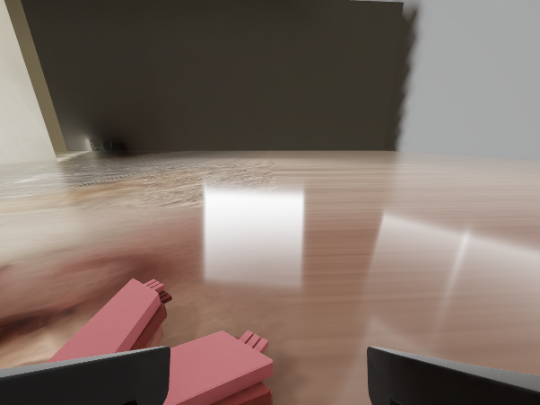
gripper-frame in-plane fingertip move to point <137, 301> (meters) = left by 0.112, then down by 0.010
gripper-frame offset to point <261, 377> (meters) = left by 0.009, then down by 0.039, then forward by 0.059
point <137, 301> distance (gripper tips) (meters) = 0.153
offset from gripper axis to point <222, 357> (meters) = left by 0.031, then down by 0.029
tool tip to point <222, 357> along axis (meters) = 0.060
